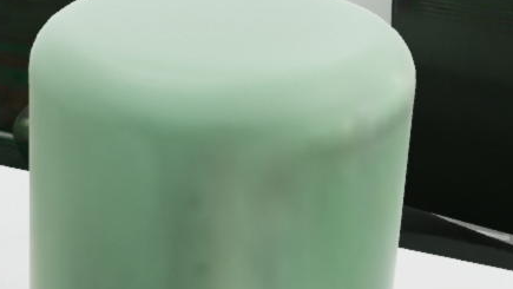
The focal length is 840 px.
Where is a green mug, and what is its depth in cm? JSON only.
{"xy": [281, 165], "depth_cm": 14.3}
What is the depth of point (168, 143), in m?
0.141
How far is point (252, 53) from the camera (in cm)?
15.3
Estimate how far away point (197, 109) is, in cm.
14.0
